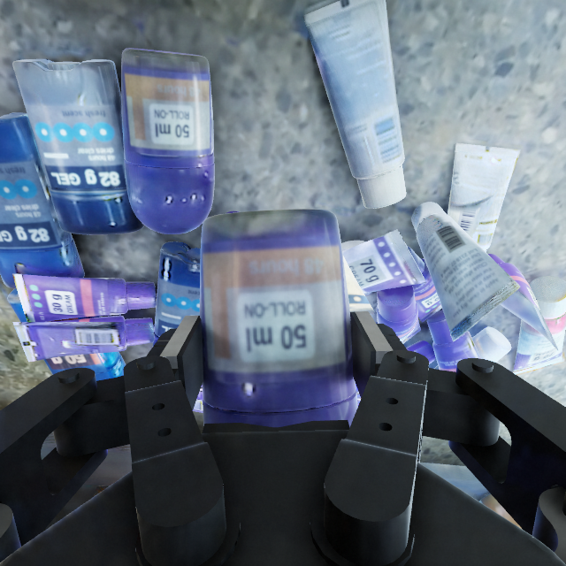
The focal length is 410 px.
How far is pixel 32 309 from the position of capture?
31.1 cm

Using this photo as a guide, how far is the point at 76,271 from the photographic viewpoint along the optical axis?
1.042ft

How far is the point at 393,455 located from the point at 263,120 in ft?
0.85

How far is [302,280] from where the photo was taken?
0.13 m

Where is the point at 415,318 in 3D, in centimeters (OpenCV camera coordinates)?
(10.8, 2.9, 33.1)

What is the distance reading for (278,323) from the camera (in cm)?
13.4

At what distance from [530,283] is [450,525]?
1.145 feet

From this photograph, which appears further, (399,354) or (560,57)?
(560,57)

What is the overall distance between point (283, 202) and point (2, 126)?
0.19 m

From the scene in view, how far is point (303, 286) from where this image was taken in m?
0.14

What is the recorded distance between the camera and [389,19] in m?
0.25

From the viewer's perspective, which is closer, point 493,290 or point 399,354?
point 399,354

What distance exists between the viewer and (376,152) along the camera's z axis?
26.2 cm

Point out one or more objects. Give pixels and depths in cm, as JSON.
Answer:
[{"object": "blue gel stick", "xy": [73, 147], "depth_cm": 26.1}, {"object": "rounded purple stick", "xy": [270, 277], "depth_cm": 13.3}, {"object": "light blue tube", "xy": [339, 55], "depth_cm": 25.1}, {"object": "purple tube", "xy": [128, 333], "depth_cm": 33.5}]

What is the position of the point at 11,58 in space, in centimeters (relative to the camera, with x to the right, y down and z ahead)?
(-17.0, -14.1, 25.5)

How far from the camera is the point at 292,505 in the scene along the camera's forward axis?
2.56 inches

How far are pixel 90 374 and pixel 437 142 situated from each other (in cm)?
27.8

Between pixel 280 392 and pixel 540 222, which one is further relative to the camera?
pixel 540 222
